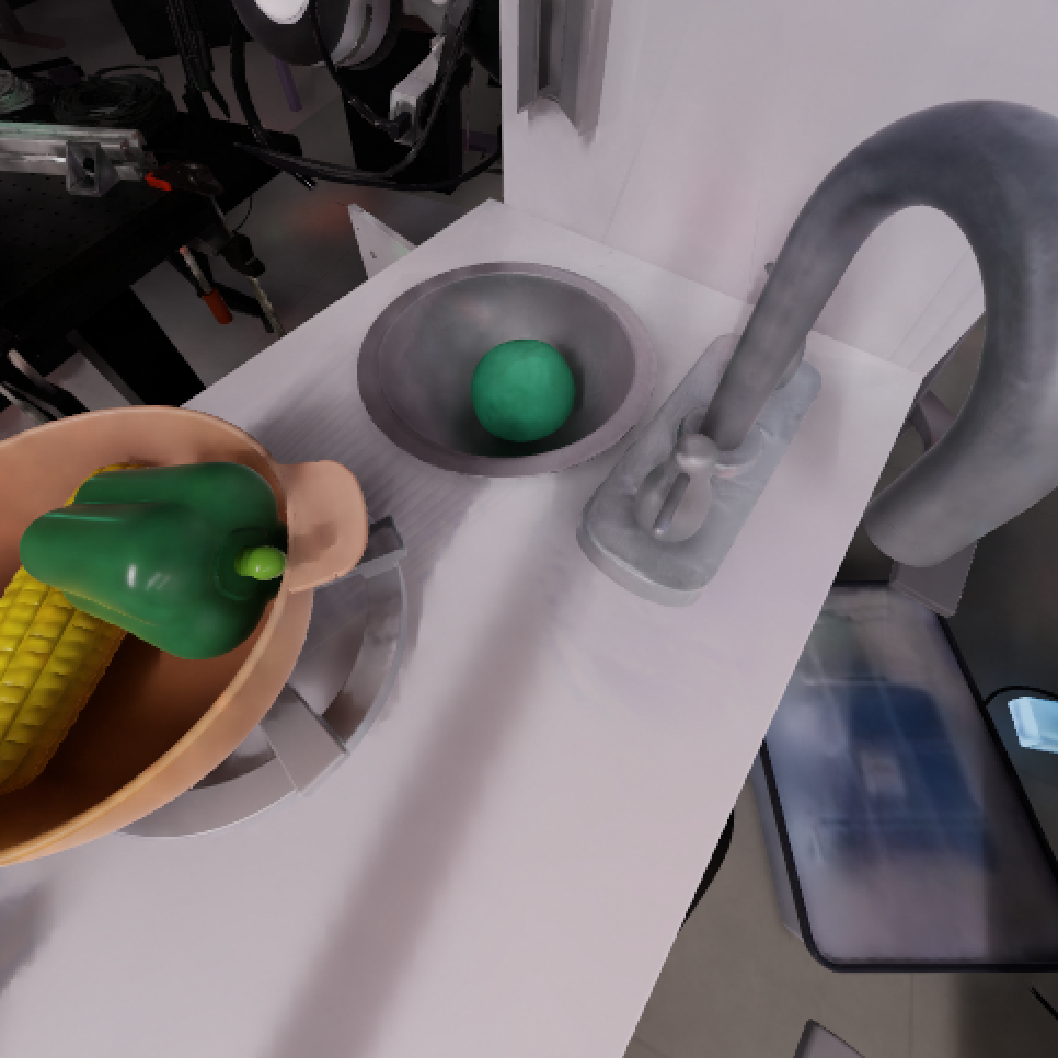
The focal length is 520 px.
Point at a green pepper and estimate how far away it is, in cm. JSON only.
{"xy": [193, 520], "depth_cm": 12.2}
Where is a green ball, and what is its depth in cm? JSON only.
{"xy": [531, 375], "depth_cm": 28.9}
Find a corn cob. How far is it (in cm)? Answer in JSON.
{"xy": [14, 728], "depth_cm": 13.0}
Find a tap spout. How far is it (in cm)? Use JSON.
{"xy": [995, 161], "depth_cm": 9.3}
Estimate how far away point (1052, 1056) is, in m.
0.743
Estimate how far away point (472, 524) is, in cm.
23.2
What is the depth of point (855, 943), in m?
0.711
